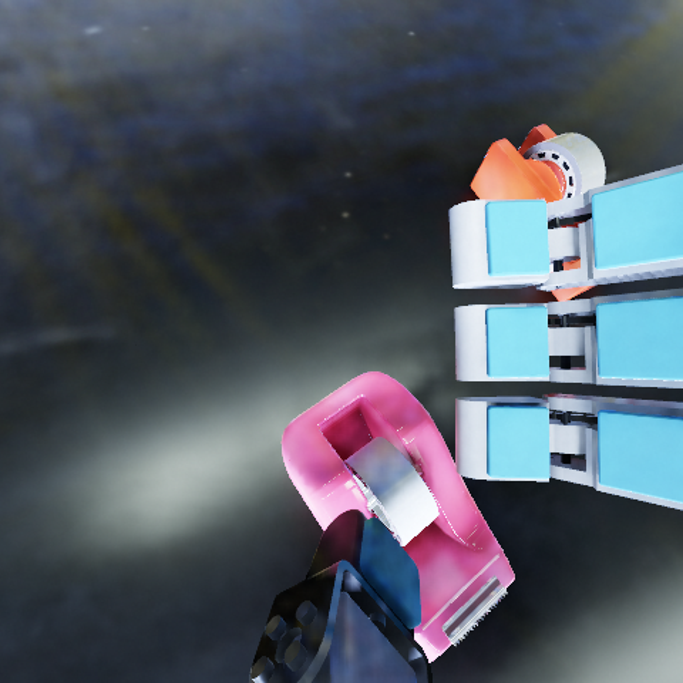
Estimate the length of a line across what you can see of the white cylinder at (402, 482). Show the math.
Physical size ≈ 1.7 cm
Edges: (375, 501), (418, 472)
Apparent size = √((418 − 375)² + (501 − 472)²) = 52 px
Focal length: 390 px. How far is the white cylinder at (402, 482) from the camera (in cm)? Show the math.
Distance from the camera = focal length × physical size ÷ apparent size = 390 × 1.7 ÷ 52 = 12.8 cm
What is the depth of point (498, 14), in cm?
30.9
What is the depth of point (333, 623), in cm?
7.3
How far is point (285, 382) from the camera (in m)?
0.18
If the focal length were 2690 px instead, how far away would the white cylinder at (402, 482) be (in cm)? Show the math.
Distance from the camera = focal length × physical size ÷ apparent size = 2690 × 1.7 ÷ 52 = 87.9 cm
